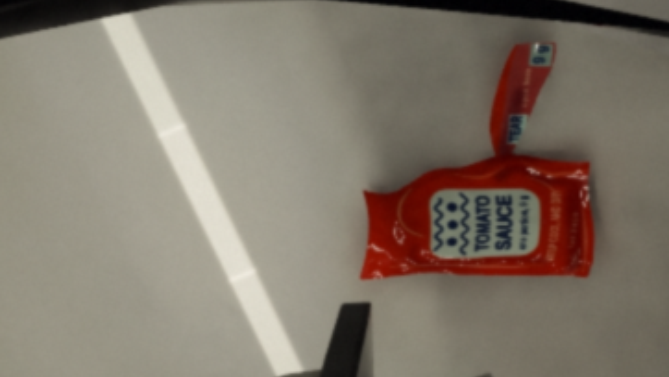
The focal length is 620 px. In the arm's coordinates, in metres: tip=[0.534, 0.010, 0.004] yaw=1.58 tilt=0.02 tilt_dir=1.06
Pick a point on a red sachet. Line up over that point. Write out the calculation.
Red sachet: at (488, 230)
Spot straight below the gripper: (519, 274)
Error right in the picture: about -0.011 m
Error up in the picture: about 0.017 m
Picture right, in the arm's axes = (cos(yaw), sin(yaw)) = (cos(1.58), sin(1.58)) = (-0.009, 1.000)
Picture up, in the arm's axes = (-sin(yaw), cos(yaw)) = (-1.000, -0.009)
Move = error right * picture right + error up * picture up = -0.011 * (-0.009, 1.000) + 0.017 * (-1.000, -0.009) = (-0.017, -0.011) m
Goal = tip + move = (0.534, 0.010) + (-0.017, -0.011) = (0.517, -0.001) m
Distance to move = sqrt((-0.017)^2 + (-0.011)^2) = 0.02025 m
Already lined up (within 0.02 m)? 0.02025 >= 0.02, so no
